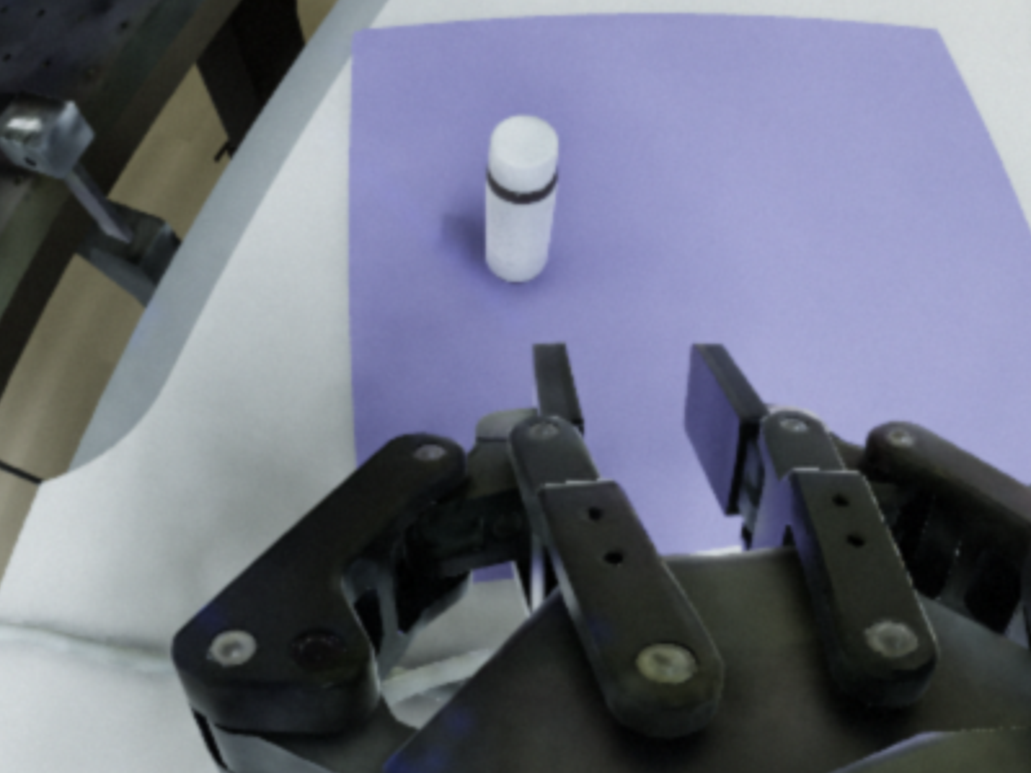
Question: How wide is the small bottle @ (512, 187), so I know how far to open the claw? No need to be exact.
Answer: around 2 centimeters

